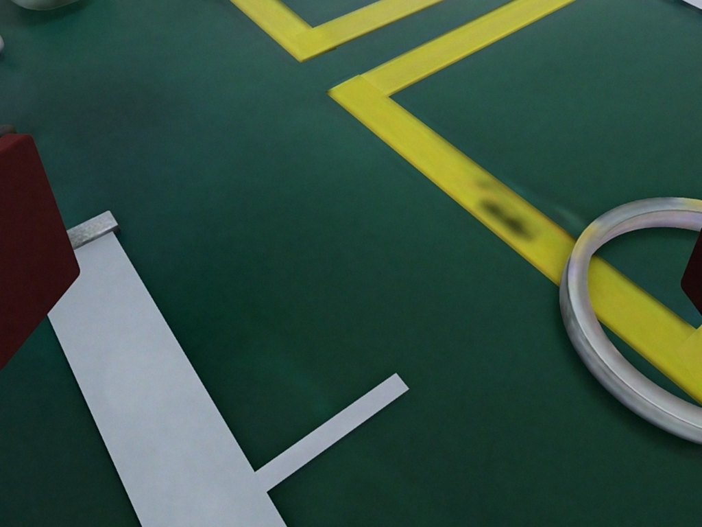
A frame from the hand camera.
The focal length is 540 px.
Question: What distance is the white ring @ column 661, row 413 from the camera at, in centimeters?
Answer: 15.8 centimeters

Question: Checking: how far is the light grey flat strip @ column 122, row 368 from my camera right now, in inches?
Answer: 7.0 inches

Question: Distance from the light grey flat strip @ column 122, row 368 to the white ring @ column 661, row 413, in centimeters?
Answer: 16.6 centimeters

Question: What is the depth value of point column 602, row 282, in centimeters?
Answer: 19.4 centimeters

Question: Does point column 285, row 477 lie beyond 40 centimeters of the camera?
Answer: no

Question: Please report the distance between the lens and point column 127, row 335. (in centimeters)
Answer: 18.4 centimeters

